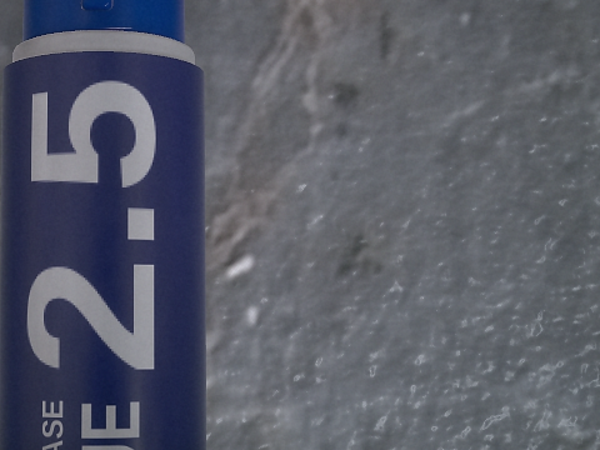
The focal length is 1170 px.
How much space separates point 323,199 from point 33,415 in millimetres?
82

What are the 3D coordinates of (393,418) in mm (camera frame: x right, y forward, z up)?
(14, 179, -29)

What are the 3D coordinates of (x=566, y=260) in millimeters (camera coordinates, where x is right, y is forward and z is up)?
(41, 185, -5)

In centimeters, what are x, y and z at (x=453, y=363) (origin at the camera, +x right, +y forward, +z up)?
(2.3, 18.1, -2.1)

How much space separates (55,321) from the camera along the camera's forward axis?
106mm

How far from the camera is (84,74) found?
10.8cm

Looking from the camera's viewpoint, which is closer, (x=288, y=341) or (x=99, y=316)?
(x=99, y=316)

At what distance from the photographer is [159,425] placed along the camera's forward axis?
0.107m

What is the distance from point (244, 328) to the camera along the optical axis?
0.177 m

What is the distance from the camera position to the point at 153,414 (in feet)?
0.351

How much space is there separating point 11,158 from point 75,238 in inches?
0.45

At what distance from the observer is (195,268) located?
11.3cm

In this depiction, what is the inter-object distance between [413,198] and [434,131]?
11 millimetres

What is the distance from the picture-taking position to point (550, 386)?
0.183 m

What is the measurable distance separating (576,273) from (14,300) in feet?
0.337

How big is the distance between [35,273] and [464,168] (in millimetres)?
92

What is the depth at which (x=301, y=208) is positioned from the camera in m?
0.179

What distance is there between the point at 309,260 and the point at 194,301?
0.068 m

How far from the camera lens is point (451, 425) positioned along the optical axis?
181 mm

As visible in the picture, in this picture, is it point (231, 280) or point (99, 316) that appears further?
point (231, 280)
